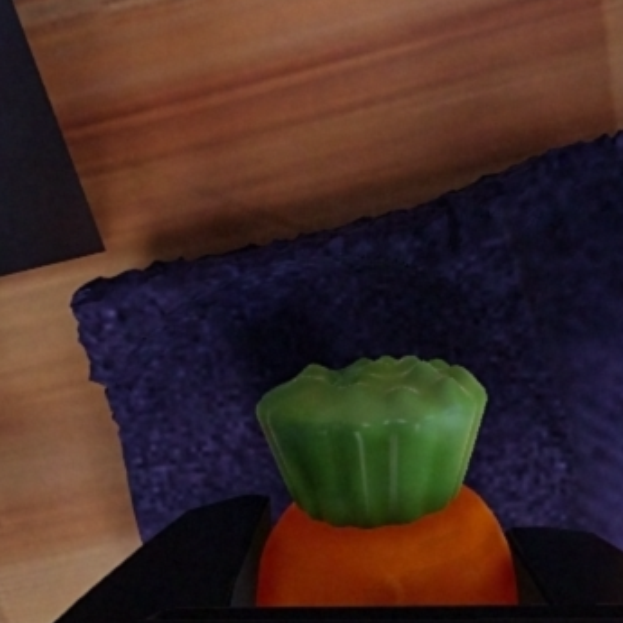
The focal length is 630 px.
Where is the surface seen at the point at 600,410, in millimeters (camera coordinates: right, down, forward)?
(53, 18, 111)

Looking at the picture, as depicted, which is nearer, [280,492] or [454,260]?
[454,260]

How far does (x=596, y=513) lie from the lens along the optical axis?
4.50 inches

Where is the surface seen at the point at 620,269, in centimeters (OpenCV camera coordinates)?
(5.2, -0.7, 10.3)

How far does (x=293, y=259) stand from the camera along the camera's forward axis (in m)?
0.103

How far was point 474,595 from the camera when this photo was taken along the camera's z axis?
0.238 ft

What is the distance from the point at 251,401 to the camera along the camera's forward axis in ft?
0.394

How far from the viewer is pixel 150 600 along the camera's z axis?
0.068 metres

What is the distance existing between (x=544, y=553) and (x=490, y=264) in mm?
47

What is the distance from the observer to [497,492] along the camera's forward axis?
0.385 feet

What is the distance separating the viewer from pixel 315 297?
0.377ft

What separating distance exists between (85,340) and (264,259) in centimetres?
3.4

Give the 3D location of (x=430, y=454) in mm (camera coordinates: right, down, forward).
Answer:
(14, 17, 74)

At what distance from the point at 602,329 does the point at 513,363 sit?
0.017 m

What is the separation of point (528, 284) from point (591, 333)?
0.016 m

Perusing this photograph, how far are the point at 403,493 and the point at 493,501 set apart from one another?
0.052m

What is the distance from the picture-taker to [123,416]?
12.1cm

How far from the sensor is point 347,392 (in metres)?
0.076

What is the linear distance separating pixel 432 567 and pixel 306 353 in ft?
0.174
